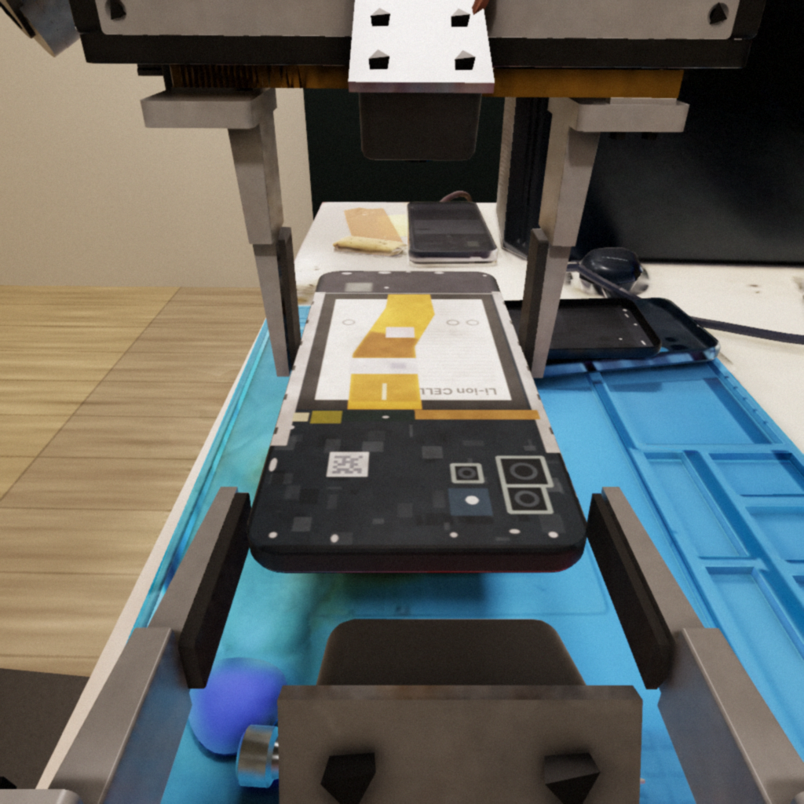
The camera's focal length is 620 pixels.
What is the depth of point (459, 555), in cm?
12.8
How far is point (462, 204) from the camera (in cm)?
69.9
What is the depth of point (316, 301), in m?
0.236
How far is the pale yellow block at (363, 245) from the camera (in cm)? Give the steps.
True size ≈ 6.7 cm
Edges: (335, 242), (402, 249)
Apparent size = √((402 − 335)² + (249 − 242)²) = 67 px
Distance = focal length × true size ÷ apparent size = 620 × 6.7 ÷ 67 = 62.0 cm
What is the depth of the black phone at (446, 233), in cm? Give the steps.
True size ≈ 8.1 cm
Edges: (407, 233), (489, 233)
Apparent size = 489 − 407 = 82 px
Distance = focal length × true size ÷ apparent size = 620 × 8.1 ÷ 82 = 61.2 cm
